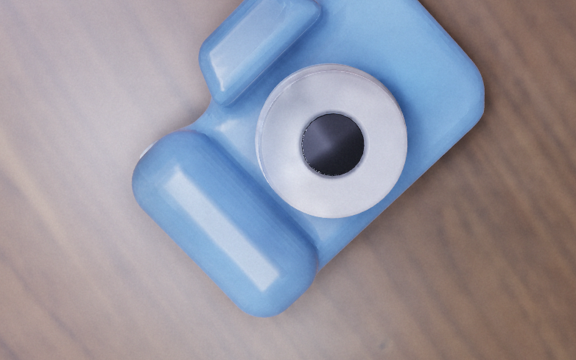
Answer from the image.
Is pixel [317, 19] in excess of 30 cm from the lens?
No
Is pixel [560, 199] in excess of 30 cm from the lens?
No
Is pixel [406, 31] in excess of 40 cm from the lens?
No
Is pixel [49, 195] in excess of 50 cm from the lens?
No
